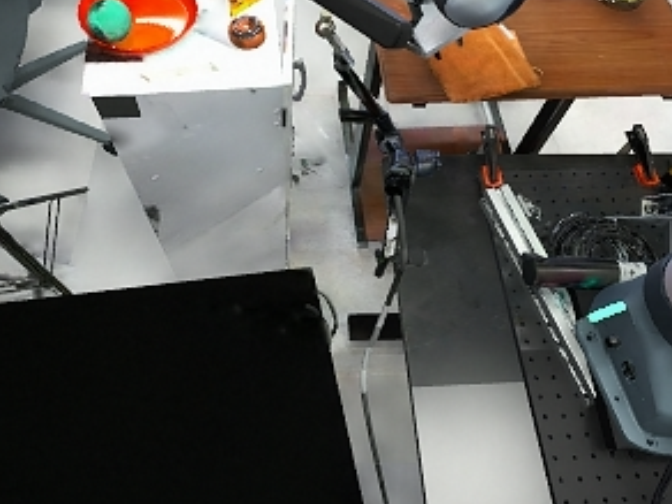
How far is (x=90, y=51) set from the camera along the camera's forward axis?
0.82m

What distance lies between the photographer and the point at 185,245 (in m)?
1.25

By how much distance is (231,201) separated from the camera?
3.641 ft

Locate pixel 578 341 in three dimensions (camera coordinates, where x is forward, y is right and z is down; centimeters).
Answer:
(75.4, 31.7, 11.4)

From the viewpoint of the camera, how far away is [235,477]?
71.5 cm

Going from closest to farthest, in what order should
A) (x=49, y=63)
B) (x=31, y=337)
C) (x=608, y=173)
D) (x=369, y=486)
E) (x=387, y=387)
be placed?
(x=31, y=337) → (x=608, y=173) → (x=369, y=486) → (x=387, y=387) → (x=49, y=63)

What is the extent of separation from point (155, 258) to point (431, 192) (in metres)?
0.95

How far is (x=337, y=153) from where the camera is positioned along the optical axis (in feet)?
5.82

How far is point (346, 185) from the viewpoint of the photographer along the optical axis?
5.659ft

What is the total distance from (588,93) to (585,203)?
216mm

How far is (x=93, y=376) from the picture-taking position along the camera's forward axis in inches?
29.55

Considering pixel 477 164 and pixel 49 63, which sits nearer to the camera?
pixel 477 164

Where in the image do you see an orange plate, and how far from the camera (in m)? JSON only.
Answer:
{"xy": [150, 14], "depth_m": 0.859}

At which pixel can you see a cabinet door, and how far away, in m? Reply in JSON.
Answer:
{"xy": [288, 116], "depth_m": 0.892}

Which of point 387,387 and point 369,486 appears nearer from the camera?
point 369,486

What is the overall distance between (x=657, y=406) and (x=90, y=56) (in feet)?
2.95

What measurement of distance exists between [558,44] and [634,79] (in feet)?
0.48

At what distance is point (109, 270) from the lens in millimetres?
1542

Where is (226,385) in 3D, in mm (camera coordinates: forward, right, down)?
(762, -151, 178)
